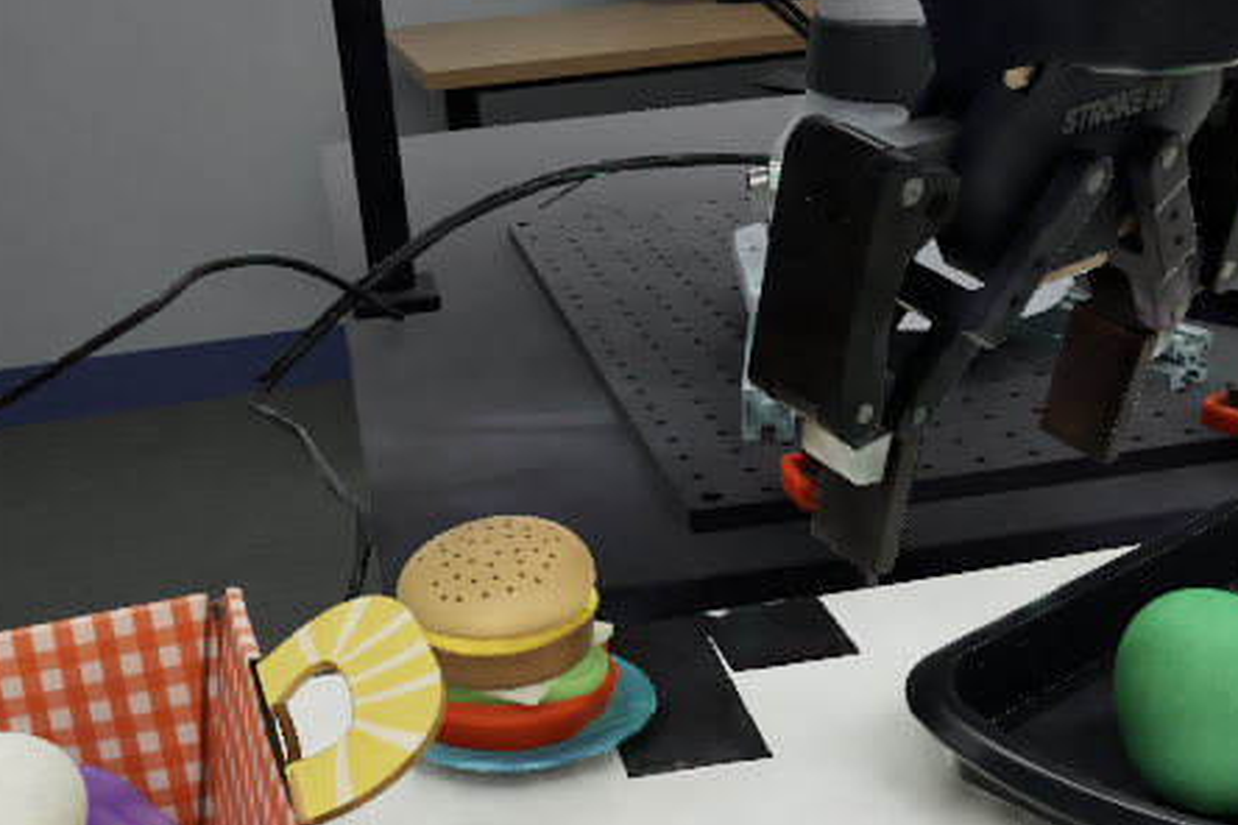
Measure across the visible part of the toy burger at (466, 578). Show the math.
Real size ≈ 6.6 cm
Endpoints: (398, 578), (593, 578)
Size in the image = 593 - 398 = 195 px
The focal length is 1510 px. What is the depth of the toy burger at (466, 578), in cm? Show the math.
Depth = focal length × real size / size in the image = 1510 × 6.6 / 195 = 51.1 cm
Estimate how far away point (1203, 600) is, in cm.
43.9
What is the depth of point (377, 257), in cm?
103.1
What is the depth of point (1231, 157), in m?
0.353
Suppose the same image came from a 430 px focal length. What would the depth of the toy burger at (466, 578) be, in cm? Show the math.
Depth = focal length × real size / size in the image = 430 × 6.6 / 195 = 14.6 cm
